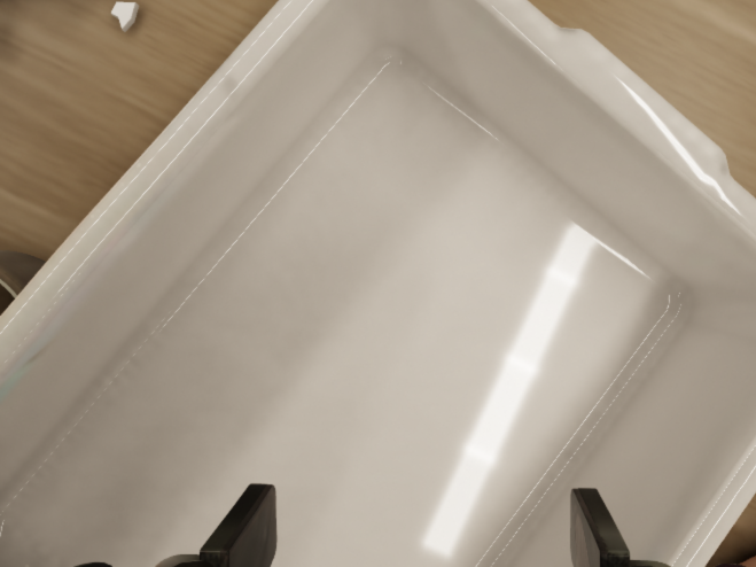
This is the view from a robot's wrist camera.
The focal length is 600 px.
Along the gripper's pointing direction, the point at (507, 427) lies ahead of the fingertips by 136 mm.
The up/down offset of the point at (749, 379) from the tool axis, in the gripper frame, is 12 mm up.
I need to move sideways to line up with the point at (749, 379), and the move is 144 mm to the right.
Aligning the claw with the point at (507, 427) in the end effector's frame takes 43 mm to the right and 32 mm down.
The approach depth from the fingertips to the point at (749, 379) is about 80 mm.
